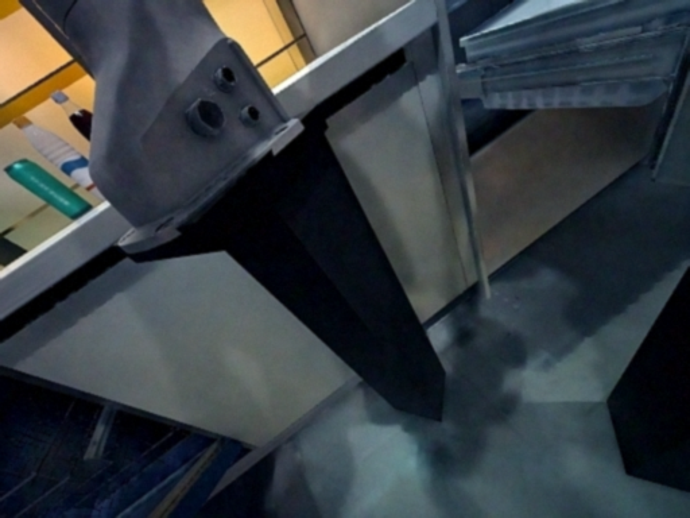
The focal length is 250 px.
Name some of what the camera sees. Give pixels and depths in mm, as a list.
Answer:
- water bottle (76,165): 656 mm

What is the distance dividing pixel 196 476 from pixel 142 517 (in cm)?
13.6

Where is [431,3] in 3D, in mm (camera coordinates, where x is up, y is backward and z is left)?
(399, -385, -136)

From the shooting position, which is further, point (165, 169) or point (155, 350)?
point (155, 350)

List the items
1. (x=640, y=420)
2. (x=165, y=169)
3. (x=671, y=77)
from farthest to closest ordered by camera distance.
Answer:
(x=640, y=420)
(x=671, y=77)
(x=165, y=169)

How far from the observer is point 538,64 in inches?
15.71

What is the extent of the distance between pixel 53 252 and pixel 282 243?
339mm

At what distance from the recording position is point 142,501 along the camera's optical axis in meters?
0.644

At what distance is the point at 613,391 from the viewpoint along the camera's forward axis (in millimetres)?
536

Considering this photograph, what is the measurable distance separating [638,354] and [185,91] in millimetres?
722

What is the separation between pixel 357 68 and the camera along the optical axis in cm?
38.6

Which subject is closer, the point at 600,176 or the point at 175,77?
the point at 175,77

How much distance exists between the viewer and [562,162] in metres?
0.763

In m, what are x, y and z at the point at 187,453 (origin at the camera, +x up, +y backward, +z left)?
(-0.622, -0.787, 0.501)

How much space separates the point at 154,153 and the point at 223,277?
1.100 feet

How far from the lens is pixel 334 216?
0.320 meters

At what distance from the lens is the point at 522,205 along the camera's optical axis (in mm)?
784

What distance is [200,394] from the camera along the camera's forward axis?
584 millimetres
